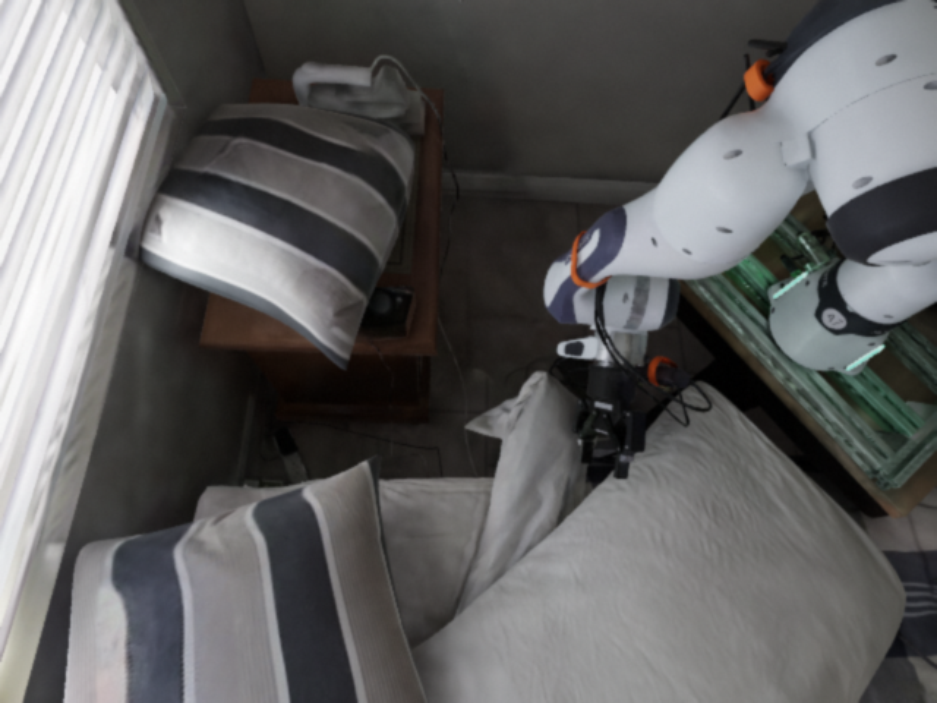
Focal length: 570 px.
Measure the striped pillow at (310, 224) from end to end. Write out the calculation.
Real size: about 40.4 cm
Edges: (171, 171), (389, 255)
Size in pixels = sqrt((389 - 171)^2 + (255 - 171)^2) = 234 px
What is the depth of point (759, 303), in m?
0.980
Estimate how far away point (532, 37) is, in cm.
139.8
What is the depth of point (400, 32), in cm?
139.5
